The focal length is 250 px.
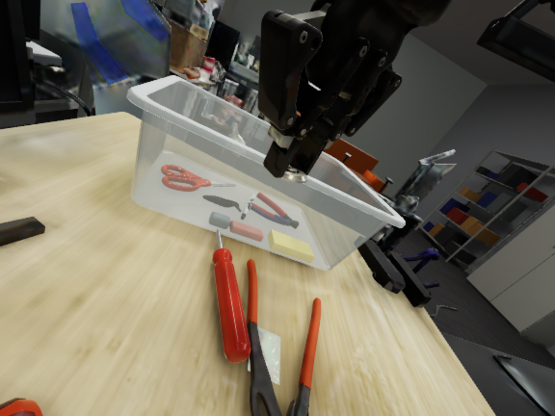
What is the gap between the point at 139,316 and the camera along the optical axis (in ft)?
0.67

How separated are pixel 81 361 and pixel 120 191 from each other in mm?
222

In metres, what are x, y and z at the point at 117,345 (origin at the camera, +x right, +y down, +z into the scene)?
(-0.122, 0.103, 0.177)

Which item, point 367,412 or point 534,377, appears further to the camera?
point 534,377

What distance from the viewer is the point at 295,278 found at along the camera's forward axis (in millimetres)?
372

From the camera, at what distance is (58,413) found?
13.3cm

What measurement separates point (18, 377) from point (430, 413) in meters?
0.38

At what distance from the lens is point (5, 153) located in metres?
0.26

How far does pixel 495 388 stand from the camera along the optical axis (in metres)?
0.48

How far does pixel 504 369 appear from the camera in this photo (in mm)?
548

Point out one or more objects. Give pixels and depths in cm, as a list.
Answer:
- clear plastic bin [198,172]: 29.2 cm
- pliers [261,373]: 21.1 cm

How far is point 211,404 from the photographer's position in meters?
0.18

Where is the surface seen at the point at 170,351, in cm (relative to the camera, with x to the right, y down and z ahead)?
(-8.8, 11.6, 19.5)

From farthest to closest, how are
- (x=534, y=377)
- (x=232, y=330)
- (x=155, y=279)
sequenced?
(x=534, y=377), (x=155, y=279), (x=232, y=330)

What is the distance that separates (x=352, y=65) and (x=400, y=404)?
0.33 metres

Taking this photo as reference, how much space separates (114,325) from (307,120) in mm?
214

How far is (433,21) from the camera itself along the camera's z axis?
15.3 centimetres

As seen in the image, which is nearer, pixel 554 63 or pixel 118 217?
pixel 118 217
